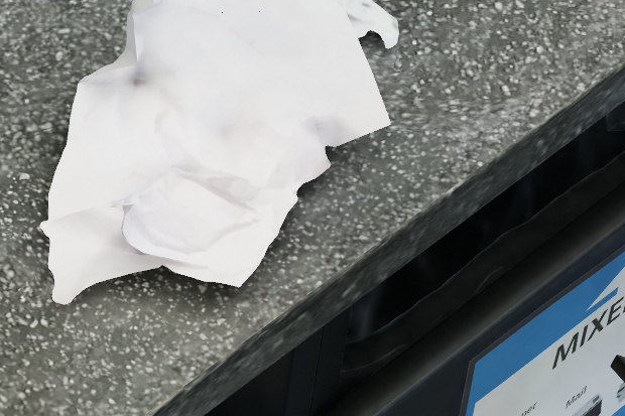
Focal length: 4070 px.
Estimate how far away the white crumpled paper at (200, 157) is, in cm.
182.4
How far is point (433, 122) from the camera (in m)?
1.908
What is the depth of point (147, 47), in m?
1.843
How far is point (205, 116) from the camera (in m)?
1.861
